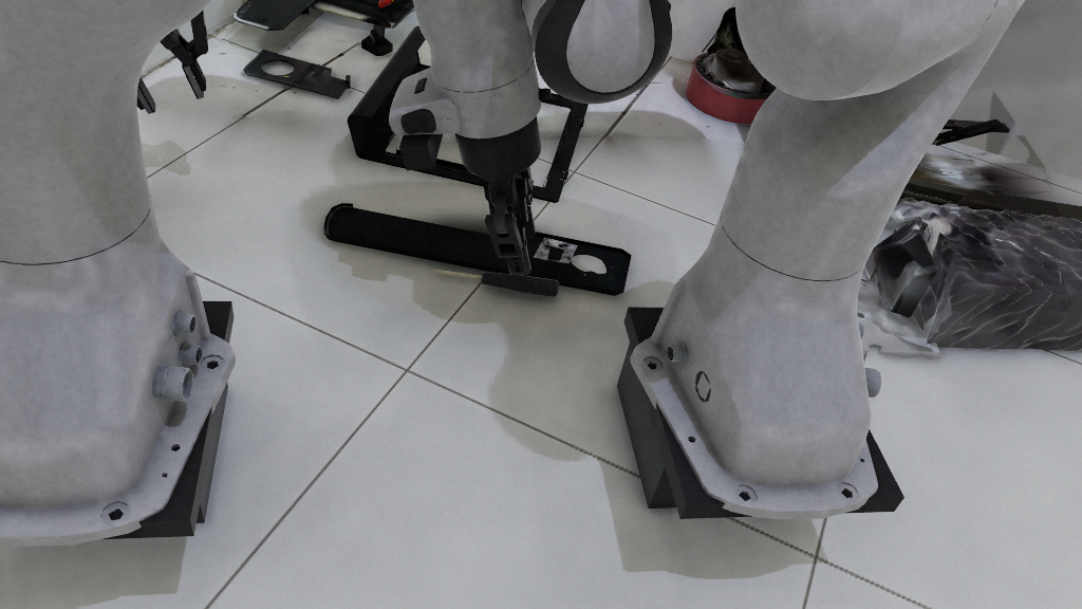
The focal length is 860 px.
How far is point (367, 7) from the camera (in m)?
1.255
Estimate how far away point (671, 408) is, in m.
0.664
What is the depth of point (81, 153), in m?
0.469
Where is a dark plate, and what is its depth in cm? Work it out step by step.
Position in the image: (300, 78)
Opposite edges: (251, 61), (350, 87)
Span in the image = √((350 − 251)² + (87 − 61)²) = 102 px
True span ≈ 14.4 cm
Depth = focal length × true span / span in the image = 860 × 14.4 / 102 = 121.4 cm
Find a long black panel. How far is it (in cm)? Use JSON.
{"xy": [437, 241], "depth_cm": 96.0}
